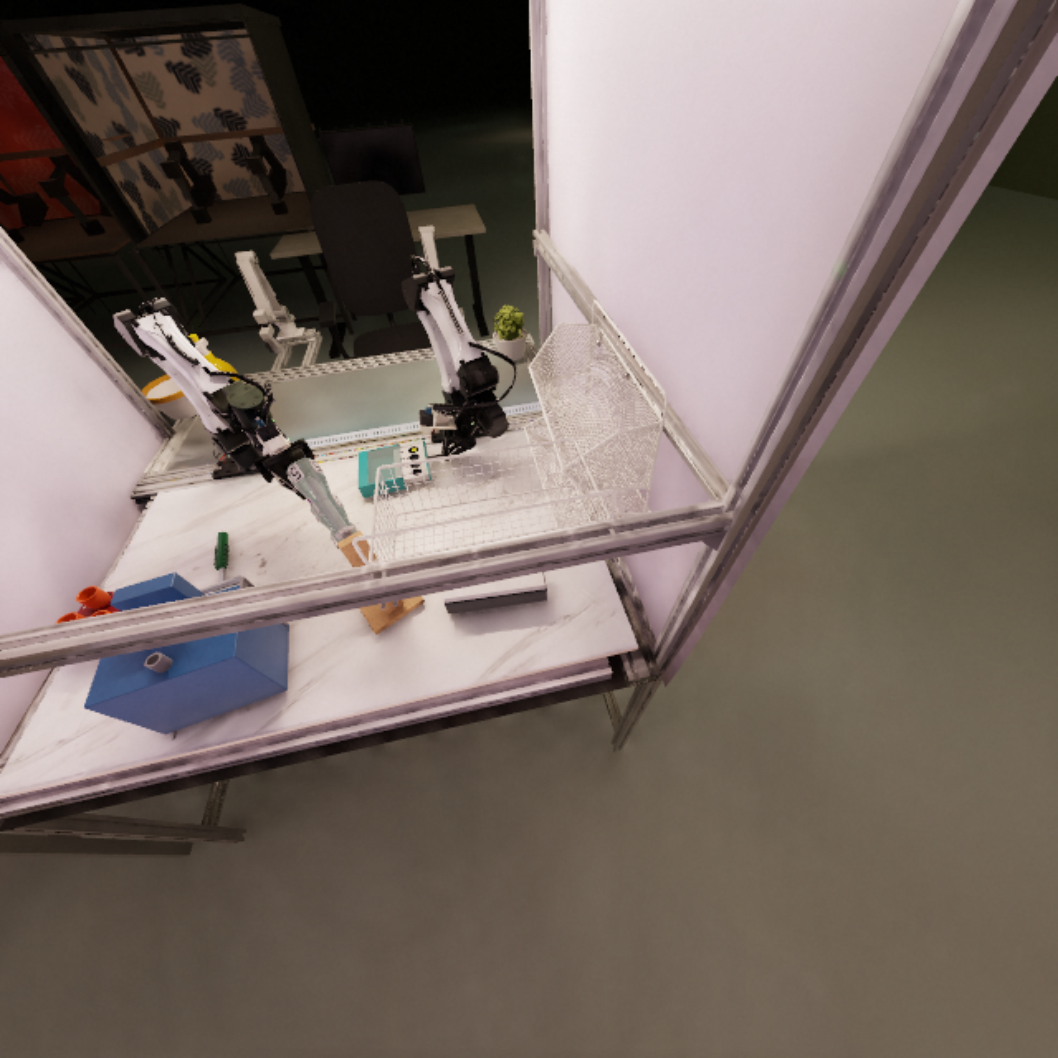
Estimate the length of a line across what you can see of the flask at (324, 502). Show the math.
Actual size ≈ 13.0 cm
Opposite edges: (297, 461), (342, 528)
Size in the image = √((342 − 297)² + (528 − 461)²) = 81 px
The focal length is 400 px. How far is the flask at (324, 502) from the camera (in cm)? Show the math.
Depth = focal length × actual size / size in the image = 400 × 13.0 / 81 = 64.2 cm
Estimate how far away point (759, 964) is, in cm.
98.1
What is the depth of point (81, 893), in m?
1.139
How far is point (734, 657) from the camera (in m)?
1.468
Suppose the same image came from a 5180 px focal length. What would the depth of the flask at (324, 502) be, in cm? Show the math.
Depth = focal length × actual size / size in the image = 5180 × 13.0 / 81 = 831.4 cm
